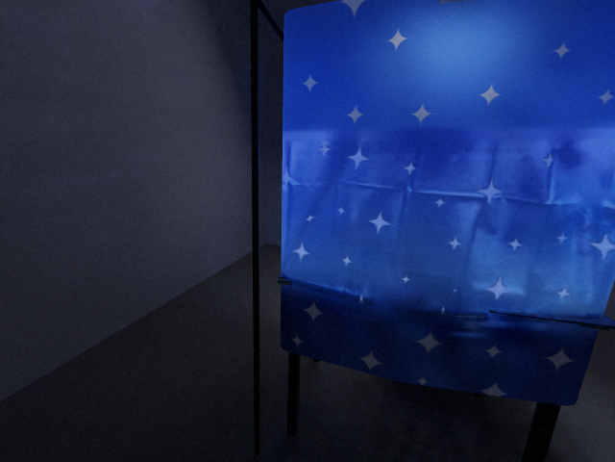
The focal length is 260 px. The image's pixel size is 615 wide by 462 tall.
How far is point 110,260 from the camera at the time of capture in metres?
1.726

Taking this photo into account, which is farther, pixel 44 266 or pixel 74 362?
pixel 74 362

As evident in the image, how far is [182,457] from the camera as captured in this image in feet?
3.427

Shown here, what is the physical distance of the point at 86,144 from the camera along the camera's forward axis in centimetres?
152.4

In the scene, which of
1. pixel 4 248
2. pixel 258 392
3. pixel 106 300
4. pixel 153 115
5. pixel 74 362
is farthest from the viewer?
pixel 153 115

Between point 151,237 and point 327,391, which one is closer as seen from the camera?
point 327,391

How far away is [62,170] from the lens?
142.4 cm

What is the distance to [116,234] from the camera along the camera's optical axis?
175.5 centimetres

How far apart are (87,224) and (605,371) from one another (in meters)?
3.285

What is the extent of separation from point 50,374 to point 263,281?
1642 mm

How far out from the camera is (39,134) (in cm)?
131.4

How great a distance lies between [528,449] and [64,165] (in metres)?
2.432

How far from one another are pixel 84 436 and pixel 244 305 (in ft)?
4.019

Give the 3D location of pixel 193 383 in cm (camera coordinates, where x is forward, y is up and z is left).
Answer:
(140.8, -81.8, 61.2)

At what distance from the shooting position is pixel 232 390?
54.08 inches

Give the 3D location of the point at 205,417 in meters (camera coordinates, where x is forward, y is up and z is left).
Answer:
(1.219, -0.865, 0.476)

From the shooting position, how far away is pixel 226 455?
3.470 ft

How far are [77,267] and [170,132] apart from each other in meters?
1.191

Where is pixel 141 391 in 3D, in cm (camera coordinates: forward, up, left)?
(134.7, -82.3, 85.2)

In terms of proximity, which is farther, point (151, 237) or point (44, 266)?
point (151, 237)

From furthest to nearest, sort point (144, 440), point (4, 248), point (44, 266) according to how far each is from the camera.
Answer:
point (44, 266)
point (4, 248)
point (144, 440)

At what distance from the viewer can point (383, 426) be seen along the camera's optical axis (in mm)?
1204

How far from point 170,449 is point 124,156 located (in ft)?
5.540
